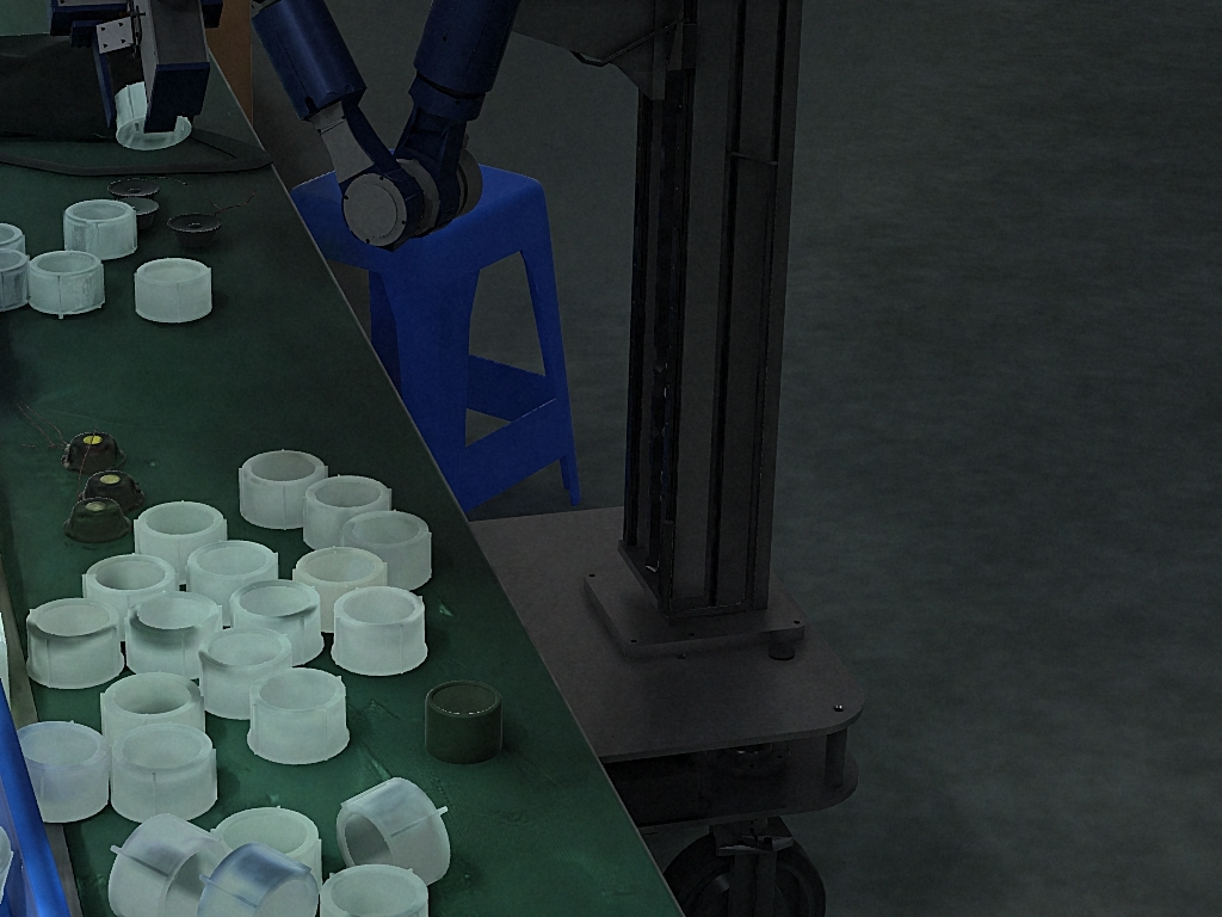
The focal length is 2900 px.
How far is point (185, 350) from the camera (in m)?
2.513
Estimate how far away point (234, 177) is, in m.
2.931
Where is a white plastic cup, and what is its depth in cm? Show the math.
Location: (67, 279)
Edge pixels: (28, 286), (103, 282)
Span in the image = √((103 - 28)² + (286 - 282)²) = 75 px
Real span ≈ 6.6 cm
Distance from the camera = focal length × real span / span in the image = 2900 × 6.6 / 75 = 255.2 cm
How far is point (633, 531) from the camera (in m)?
2.974
